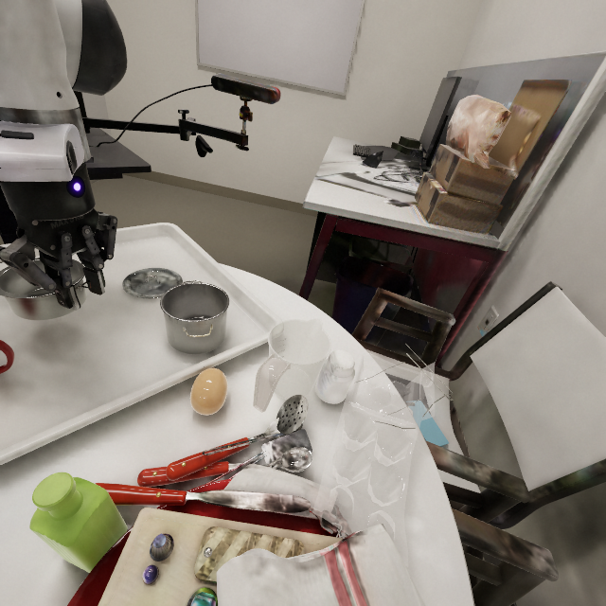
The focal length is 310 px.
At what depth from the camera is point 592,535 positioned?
66.3 centimetres

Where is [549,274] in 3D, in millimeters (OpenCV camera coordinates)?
(756, -89, 947)

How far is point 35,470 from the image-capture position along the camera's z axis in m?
0.311

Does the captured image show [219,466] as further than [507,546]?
No

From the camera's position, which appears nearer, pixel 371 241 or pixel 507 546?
pixel 507 546

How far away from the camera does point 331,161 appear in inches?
69.74

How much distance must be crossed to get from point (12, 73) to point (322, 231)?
97.8 cm

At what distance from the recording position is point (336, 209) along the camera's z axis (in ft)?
3.709

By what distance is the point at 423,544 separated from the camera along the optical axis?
316 millimetres

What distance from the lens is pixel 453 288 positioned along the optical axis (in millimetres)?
1573

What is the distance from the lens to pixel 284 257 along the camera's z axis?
90.29 inches

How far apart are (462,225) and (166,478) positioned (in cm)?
120.1

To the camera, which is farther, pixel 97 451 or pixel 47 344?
pixel 47 344

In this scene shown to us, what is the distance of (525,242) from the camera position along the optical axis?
1.094m

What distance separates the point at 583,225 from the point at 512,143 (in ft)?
1.303

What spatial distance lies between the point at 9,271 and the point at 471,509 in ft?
2.949

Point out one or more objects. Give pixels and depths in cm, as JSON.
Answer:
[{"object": "clear measuring cup", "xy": [303, 367], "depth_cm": 37.5}, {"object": "knife", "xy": [265, 504], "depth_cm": 29.2}, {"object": "green bottle", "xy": [77, 508], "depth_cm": 21.7}, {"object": "red-handled utensil", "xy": [151, 476], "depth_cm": 31.2}, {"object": "steel pot", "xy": [203, 309], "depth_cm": 51.7}]

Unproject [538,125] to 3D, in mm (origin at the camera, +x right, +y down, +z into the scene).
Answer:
(719, -543, 944)
